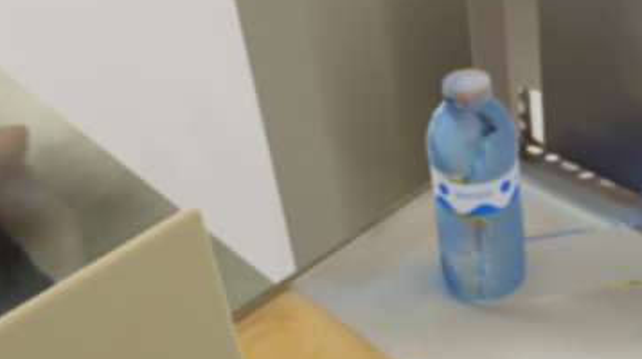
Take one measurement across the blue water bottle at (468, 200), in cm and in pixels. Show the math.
Actual span ≈ 5.5 cm
Edges: (435, 204), (519, 194)
Apparent span = √((519 - 435)² + (204 - 194)²) = 85 px
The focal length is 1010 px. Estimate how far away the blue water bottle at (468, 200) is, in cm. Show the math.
Depth = focal length · actual span / apparent span = 1010 · 5.5 / 85 = 65.4 cm
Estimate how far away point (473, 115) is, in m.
0.618
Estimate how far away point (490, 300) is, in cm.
68.8
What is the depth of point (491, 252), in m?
0.659
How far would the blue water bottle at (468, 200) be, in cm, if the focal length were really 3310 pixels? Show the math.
Depth = focal length · actual span / apparent span = 3310 · 5.5 / 85 = 214.2 cm
